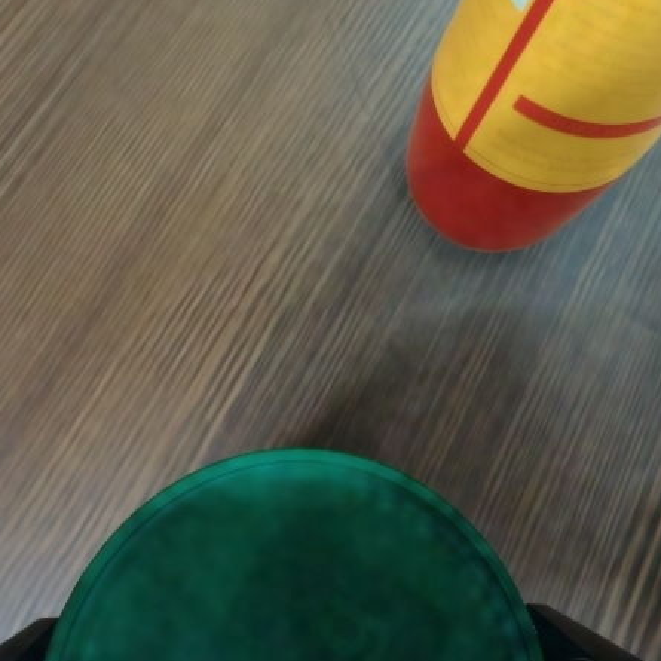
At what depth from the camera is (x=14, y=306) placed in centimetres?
17.6

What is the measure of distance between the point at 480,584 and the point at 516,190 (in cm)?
10.3

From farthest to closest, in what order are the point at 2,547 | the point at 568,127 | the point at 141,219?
the point at 141,219
the point at 2,547
the point at 568,127

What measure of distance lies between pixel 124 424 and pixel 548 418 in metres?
0.133

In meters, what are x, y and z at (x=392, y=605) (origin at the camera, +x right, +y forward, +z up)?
(0.008, 0.074, -0.037)

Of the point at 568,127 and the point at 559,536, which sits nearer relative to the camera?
the point at 568,127

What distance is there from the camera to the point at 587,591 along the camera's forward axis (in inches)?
6.57

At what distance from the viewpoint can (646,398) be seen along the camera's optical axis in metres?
0.184

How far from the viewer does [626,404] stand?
0.183 m

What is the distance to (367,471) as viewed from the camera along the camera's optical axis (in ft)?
0.259

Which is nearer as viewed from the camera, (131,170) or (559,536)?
(559,536)

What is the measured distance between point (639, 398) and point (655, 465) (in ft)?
0.070

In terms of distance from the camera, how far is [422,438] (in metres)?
0.175

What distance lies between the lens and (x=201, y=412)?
17.2 cm

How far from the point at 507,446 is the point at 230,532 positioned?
0.123 metres

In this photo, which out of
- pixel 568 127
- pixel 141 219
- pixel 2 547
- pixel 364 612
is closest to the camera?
pixel 364 612

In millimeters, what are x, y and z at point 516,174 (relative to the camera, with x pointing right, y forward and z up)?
(45, 141, 38)

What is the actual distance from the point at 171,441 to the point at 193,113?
0.115m

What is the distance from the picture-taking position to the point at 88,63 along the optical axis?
202 mm

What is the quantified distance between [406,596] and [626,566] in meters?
0.128

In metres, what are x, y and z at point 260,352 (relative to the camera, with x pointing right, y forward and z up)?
(-0.023, 0.178, -0.007)

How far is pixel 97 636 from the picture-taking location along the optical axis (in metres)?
0.070

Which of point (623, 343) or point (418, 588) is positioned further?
point (623, 343)
